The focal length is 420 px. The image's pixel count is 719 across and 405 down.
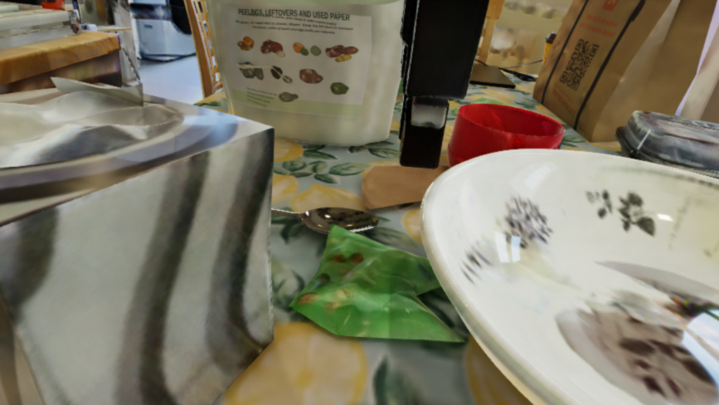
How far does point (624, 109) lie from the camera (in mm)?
632

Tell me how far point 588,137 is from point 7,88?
814 mm

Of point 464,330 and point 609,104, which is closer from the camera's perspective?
point 464,330

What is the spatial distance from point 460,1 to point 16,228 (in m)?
0.156

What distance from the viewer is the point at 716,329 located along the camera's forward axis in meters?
0.268

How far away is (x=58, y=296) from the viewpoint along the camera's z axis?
12.2 cm

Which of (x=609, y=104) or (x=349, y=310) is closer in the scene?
(x=349, y=310)

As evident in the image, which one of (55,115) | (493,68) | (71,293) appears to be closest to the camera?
(71,293)

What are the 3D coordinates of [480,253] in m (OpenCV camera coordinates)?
(0.087, 0.036, 0.294)

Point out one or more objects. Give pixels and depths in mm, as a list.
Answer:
- dark tablet (483, 71): 1074 mm
- striped tissue box (103, 231): 128 mm
- green packet (347, 302): 261 mm

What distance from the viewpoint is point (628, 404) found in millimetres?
211

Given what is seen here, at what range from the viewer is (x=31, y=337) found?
0.388ft

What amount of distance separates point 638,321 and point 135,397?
0.939 ft

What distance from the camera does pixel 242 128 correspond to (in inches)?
7.09

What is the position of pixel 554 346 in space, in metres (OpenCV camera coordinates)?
(0.114, 0.083, 0.241)

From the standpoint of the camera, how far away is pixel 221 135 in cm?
17.0

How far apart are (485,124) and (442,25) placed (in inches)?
14.86

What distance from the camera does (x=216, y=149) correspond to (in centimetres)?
15.9
